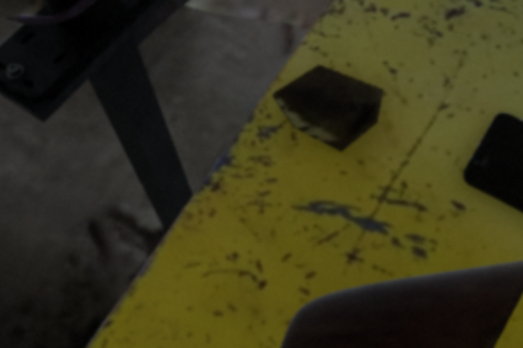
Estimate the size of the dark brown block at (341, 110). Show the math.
True size ~ 7.5 cm
Edges: (288, 83), (373, 126)
Size in pixels = sqrt((373 - 288)**2 + (126 - 83)**2) = 95 px
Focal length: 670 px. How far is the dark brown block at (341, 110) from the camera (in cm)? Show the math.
Distance = focal length * true size / size in pixels = 670 * 7.5 / 95 = 52.9 cm
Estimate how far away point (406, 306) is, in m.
0.34
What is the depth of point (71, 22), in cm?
57.5
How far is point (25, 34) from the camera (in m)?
0.59
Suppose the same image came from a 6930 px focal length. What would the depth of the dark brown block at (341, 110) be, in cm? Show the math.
Distance = focal length * true size / size in pixels = 6930 * 7.5 / 95 = 547.1 cm
